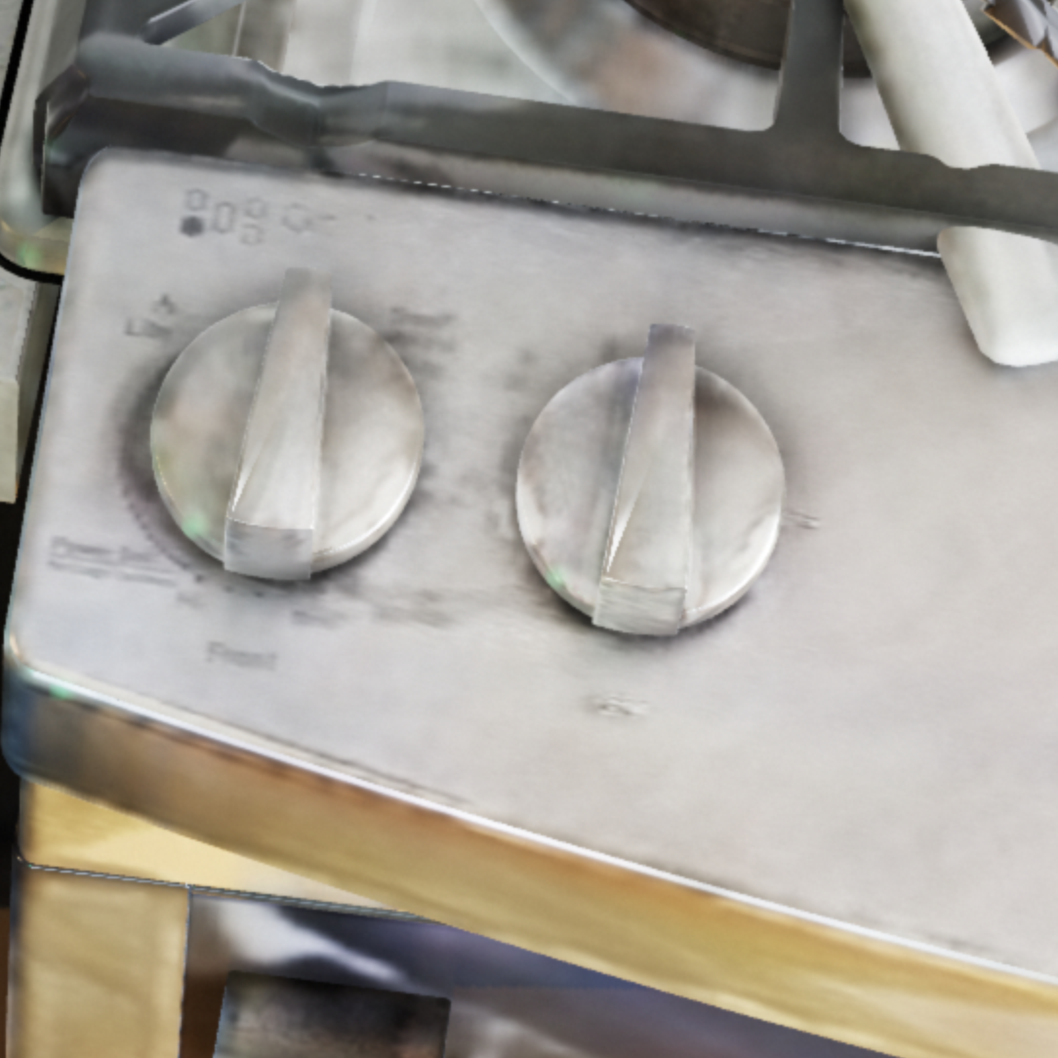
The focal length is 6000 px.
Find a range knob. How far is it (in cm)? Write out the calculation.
Position in the image: (303, 395)
Opposite edges: (179, 525), (396, 351)
Size in the image = √((396 − 179)² + (525 − 351)²) = 278 px
Physical size ≈ 5.3 cm
Depth = focal length × physical size ÷ size in the image = 6000 × 5.3 ÷ 278 = 114.4 cm
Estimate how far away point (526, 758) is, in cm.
112.2
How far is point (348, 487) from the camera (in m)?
1.124
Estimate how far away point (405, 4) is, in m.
1.276
